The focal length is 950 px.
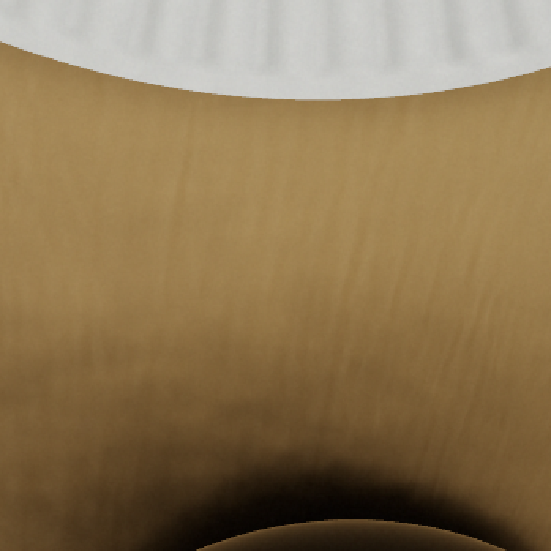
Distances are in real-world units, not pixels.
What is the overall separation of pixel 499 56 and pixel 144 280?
8.8 centimetres

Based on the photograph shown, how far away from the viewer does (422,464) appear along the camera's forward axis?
22.1cm

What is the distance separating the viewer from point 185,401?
0.696ft

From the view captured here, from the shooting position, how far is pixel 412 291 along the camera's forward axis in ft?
0.628

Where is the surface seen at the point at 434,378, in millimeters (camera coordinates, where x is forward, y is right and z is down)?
(205, 34, 22)

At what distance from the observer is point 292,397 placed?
0.210 m

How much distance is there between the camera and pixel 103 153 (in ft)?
0.579

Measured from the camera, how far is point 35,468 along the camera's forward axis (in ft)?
0.742

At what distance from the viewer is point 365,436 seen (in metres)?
0.216

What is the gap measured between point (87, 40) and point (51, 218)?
0.052 m

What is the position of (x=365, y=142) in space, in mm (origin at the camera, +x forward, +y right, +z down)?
(172, 16, -24)

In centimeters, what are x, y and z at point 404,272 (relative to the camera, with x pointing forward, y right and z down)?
(18.9, 2.6, -0.1)

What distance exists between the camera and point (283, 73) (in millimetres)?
141

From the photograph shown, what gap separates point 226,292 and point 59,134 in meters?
0.045

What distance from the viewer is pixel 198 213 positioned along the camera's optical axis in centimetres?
18.3
